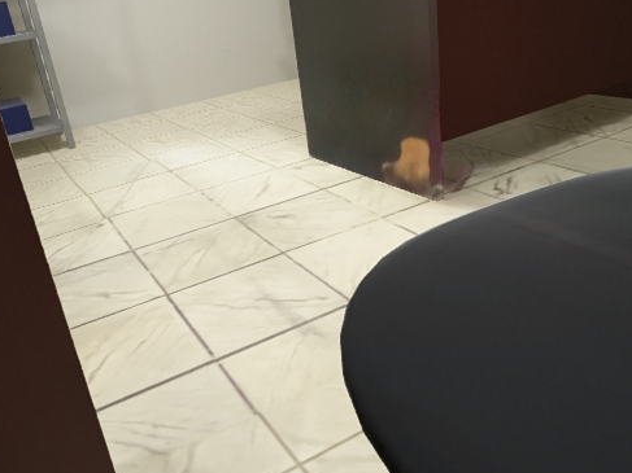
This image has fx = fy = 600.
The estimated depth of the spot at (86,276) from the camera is 1.47 metres.
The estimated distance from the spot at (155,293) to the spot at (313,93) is 0.96 metres.
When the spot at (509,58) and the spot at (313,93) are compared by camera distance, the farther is the spot at (313,93).
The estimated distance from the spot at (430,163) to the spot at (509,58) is 0.37 metres.
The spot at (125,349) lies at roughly 1.16 metres from the camera.
